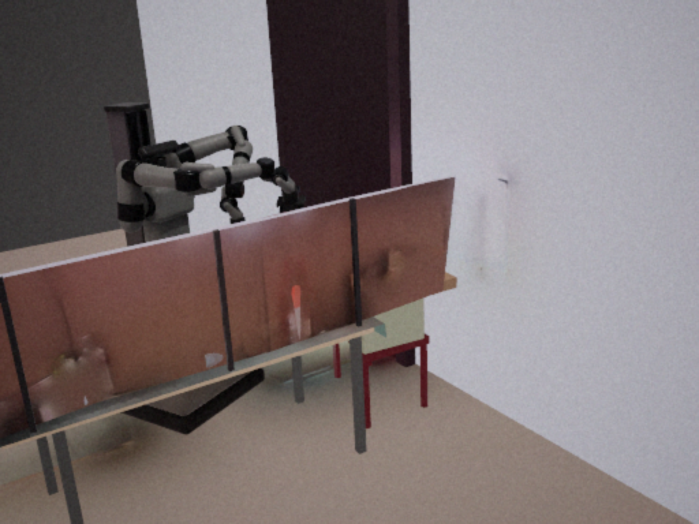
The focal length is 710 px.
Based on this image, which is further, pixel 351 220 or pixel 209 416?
pixel 209 416

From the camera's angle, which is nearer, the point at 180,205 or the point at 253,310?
the point at 253,310

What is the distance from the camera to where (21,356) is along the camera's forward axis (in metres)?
1.783

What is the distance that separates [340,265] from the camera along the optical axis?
7.525ft

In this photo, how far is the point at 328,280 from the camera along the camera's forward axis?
227.9cm

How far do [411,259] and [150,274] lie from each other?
937 mm

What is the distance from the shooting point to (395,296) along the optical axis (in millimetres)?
2476

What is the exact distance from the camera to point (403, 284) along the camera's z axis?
2.485 metres

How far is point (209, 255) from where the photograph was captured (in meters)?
2.013

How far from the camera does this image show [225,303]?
203.1cm

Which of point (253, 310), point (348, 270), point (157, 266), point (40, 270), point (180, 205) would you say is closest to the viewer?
point (40, 270)

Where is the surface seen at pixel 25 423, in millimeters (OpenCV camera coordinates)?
(-843, 421, 1844)

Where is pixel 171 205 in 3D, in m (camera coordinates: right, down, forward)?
(-0.653, -0.208, 2.600)

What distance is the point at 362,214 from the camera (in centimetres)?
229.5

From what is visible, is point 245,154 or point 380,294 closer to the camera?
point 380,294

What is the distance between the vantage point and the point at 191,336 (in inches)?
80.87

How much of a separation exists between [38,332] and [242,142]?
119.2 cm

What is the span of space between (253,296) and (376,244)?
0.471 meters

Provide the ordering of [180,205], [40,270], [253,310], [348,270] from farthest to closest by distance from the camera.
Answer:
[180,205] > [348,270] > [253,310] > [40,270]

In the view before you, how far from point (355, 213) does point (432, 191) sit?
343 mm

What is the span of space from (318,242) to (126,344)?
2.140 feet

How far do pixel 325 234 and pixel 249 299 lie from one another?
319 mm

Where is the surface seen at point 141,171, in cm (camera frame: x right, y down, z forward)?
(-71.4, -31.1, 243.2)
